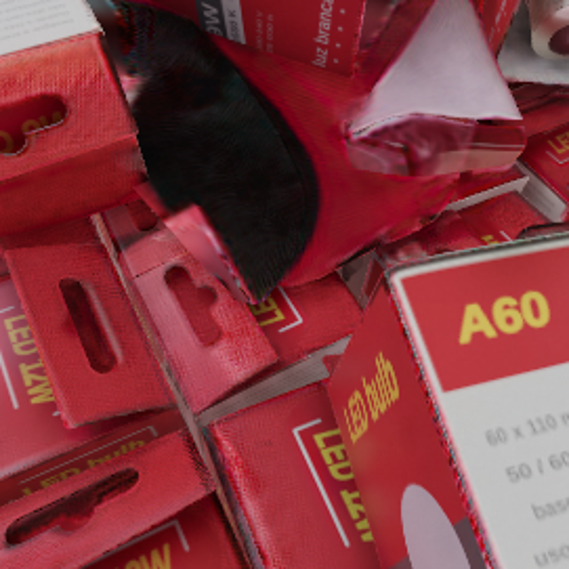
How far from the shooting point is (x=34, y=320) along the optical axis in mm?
147

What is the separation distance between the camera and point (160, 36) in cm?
21.6

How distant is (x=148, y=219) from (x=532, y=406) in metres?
0.13

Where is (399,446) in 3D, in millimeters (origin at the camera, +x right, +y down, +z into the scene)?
(20, 28, 98)

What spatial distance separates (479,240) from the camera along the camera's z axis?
18.5 centimetres

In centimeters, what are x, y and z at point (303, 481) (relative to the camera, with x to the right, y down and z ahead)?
(0.5, 4.8, 13.7)

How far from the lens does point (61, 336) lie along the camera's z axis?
147 mm

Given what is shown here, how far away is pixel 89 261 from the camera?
167 mm

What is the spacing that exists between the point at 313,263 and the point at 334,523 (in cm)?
7.4

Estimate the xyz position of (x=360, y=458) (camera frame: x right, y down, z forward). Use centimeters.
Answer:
(1.7, 3.9, 12.5)

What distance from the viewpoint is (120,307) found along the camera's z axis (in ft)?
0.52

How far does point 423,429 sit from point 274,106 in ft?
0.48

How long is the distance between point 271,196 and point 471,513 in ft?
0.39

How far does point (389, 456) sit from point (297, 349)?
0.194ft

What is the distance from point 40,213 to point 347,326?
0.309ft

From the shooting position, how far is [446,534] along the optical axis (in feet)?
0.28

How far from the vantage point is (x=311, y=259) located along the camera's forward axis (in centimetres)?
17.2

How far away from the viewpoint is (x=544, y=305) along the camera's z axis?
94 mm
